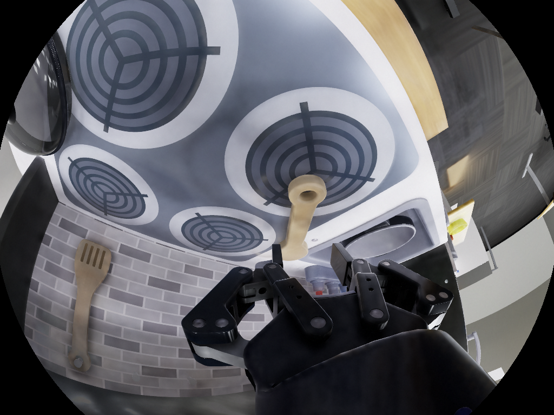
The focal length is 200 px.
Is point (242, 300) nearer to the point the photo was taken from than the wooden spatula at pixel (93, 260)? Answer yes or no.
yes

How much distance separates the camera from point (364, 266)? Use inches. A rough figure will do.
5 inches

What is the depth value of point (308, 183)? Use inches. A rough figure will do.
5 inches

